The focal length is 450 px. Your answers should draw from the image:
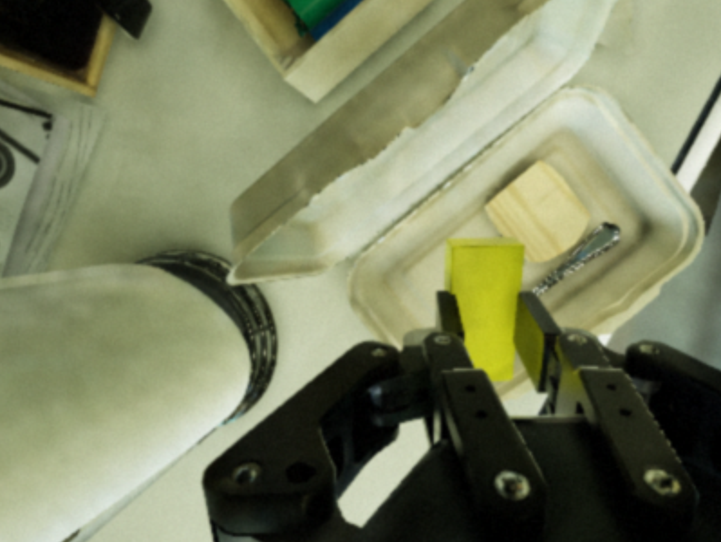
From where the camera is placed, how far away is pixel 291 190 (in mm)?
201

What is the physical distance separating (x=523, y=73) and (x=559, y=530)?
0.282m

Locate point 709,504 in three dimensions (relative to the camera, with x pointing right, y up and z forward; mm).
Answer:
(62, -41, 69)

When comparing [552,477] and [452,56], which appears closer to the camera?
[552,477]

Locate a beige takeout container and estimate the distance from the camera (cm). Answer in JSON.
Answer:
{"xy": [476, 76], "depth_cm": 26.2}

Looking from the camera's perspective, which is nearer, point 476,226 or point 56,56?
point 476,226

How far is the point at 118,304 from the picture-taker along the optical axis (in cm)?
29.3

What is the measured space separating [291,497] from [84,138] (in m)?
0.452

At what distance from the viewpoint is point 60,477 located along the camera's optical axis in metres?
0.221

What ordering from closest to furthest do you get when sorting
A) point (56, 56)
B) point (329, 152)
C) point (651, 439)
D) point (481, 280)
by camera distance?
1. point (651, 439)
2. point (481, 280)
3. point (329, 152)
4. point (56, 56)

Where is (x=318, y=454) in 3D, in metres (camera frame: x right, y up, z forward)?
(-0.007, -0.035, 0.086)

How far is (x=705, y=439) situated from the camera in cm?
9.7

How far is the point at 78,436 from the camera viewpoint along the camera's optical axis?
23.0 cm

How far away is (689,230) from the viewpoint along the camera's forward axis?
28.6 cm

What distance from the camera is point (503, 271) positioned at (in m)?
0.158

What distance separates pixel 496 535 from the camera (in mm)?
68

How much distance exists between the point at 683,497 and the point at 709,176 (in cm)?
117.4

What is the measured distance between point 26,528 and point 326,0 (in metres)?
0.354
